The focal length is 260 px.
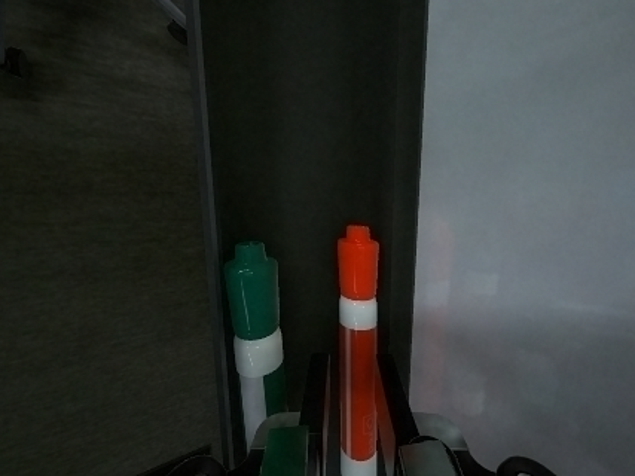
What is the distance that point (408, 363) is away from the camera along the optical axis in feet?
0.400

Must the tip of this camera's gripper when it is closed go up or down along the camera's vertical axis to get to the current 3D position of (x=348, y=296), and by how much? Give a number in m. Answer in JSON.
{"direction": "up", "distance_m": 0.032}

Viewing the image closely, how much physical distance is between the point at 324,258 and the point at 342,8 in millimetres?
99

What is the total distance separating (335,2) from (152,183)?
898mm

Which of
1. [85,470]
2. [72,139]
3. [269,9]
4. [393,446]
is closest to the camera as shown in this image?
[393,446]

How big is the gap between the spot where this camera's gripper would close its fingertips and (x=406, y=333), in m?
0.033

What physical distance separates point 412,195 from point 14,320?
3.517ft

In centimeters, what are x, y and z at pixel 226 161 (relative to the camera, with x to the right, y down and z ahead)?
(-2.9, -2.5, 8.9)

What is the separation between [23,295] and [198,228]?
44.2 centimetres

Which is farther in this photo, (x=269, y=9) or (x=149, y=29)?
(x=149, y=29)

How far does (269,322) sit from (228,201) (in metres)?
0.043

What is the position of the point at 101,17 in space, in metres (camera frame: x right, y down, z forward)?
(-0.560, -0.581, 0.741)

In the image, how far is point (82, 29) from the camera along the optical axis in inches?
28.68

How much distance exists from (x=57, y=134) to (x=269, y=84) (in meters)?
0.939

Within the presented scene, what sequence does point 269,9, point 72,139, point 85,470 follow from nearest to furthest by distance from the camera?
point 269,9 → point 72,139 → point 85,470

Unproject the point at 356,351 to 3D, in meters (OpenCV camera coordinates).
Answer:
(0.017, 0.048, 0.107)

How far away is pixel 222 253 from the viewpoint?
0.089 metres

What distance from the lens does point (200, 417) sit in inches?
39.59

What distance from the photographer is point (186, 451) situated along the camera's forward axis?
100.1cm

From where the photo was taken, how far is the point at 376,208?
0.114 meters

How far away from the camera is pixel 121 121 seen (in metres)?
0.788

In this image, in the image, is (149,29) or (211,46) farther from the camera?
(149,29)

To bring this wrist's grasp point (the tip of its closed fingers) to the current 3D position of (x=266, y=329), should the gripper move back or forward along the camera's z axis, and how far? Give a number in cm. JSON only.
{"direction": "back", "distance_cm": 1.9}

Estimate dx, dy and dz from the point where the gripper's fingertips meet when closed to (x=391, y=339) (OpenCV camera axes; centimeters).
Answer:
(2.0, -1.0, 1.0)

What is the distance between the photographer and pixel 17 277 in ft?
2.440

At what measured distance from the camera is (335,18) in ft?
0.327

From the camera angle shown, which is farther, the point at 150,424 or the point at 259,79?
the point at 150,424
